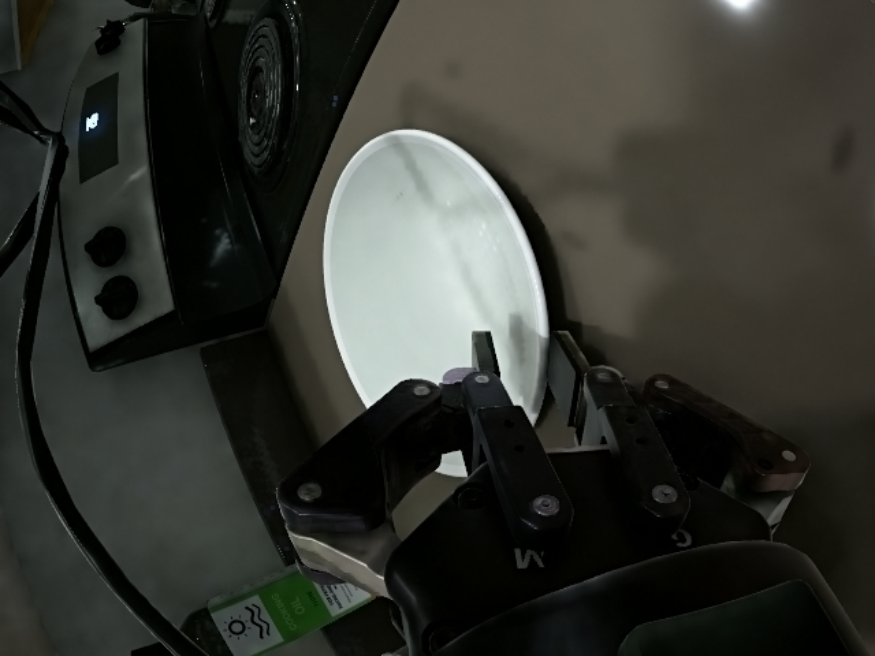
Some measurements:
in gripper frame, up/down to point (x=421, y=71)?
Up: 12.7 cm
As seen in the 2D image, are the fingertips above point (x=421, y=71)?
No
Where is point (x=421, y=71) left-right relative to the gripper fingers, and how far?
Left: 4.2 cm
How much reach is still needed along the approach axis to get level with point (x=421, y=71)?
9.9 cm
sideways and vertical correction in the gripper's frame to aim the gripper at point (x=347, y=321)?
Left: 10.0 cm / down: 4.3 cm
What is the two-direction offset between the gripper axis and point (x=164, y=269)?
Left: 35.4 cm / down: 2.9 cm
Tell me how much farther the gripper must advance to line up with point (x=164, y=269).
26.6 cm
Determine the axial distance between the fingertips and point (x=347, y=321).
13.6 cm
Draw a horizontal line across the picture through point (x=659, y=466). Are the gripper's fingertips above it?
Yes
